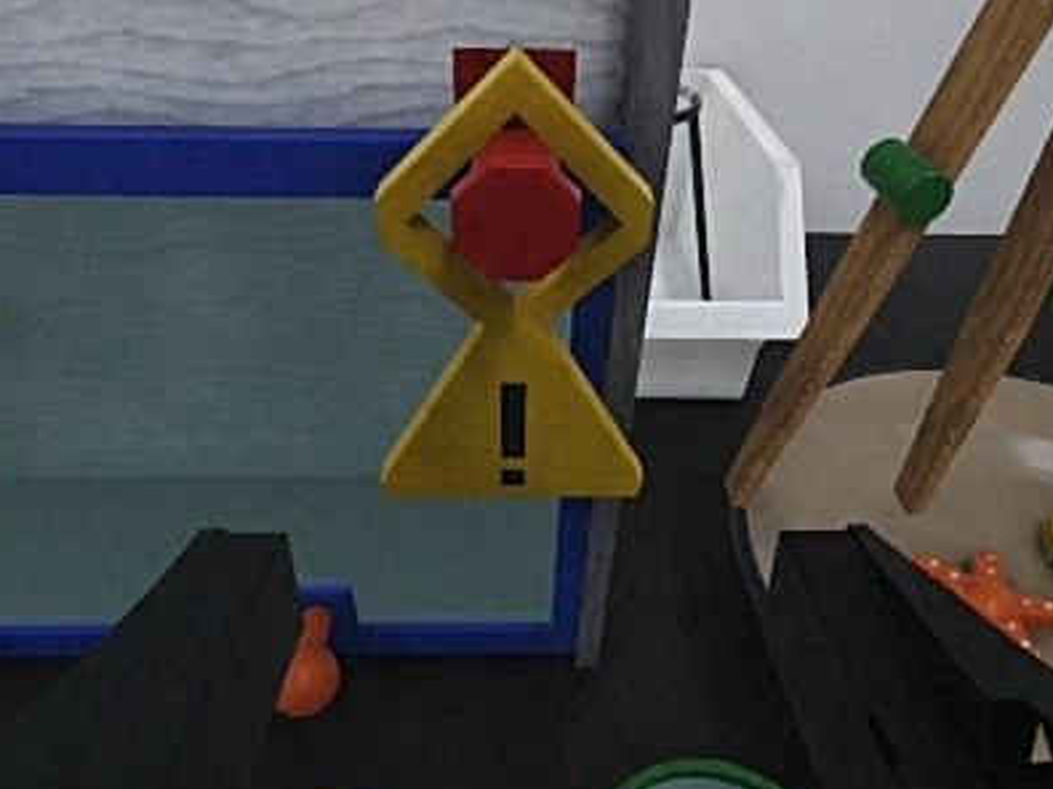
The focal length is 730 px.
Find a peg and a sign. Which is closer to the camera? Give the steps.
Peg: at (526, 217), depth ≈ 10.7 cm
Sign: at (521, 385), depth ≈ 15.2 cm
Comparison: 10.7 < 15.2
Closer: peg
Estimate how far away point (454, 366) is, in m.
0.15
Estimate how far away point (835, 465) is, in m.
0.29
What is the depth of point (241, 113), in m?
0.15
